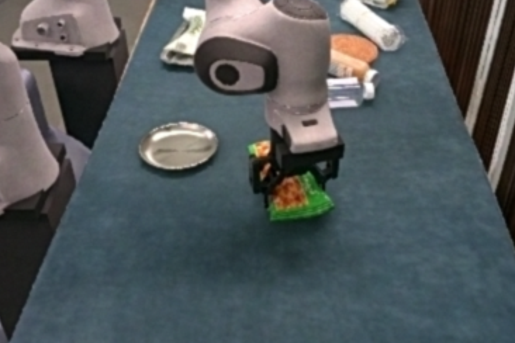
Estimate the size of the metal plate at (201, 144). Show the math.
Real size ≈ 13.4 cm
Edges: (139, 146), (216, 146)
Size in pixels = 216 − 139 = 77 px
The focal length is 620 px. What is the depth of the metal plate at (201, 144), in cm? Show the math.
Distance from the camera = focal length × real size / size in pixels = 620 × 13.4 / 77 = 107.9 cm
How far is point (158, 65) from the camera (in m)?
1.35
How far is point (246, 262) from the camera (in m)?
0.91
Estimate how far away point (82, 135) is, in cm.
149.7
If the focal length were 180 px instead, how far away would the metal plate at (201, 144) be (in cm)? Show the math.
Distance from the camera = focal length × real size / size in pixels = 180 × 13.4 / 77 = 31.3 cm
